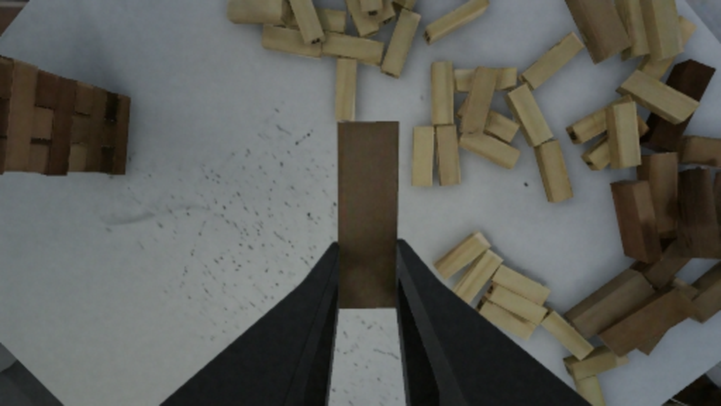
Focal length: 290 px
Estimate depth: the light block near (549, 322). In millimeters, please.
258 mm
How far off is the brown block near (368, 275) from whoever took this picture? In millimeters, please.
109 mm
Depth to the spot at pixel (126, 343), please. In millimeters, please.
287 mm
Which has the lower depth value, the spot at pixel (103, 363) or the spot at pixel (365, 16)?
The spot at pixel (365, 16)
Estimate the distance that separates the spot at pixel (635, 298) and the brown block near (368, 275). In millimeters, please.
278 mm
Measure how far the light block near (549, 322) and the spot at pixel (365, 16) are from each other. In millimeters, please.
306 mm
How far is the spot at pixel (103, 363) away from the spot at pixel (314, 38)? In millimeters, please.
369 mm
Please report the distance between the lens and the spot at pixel (65, 75). In millimeters, please.
263 mm
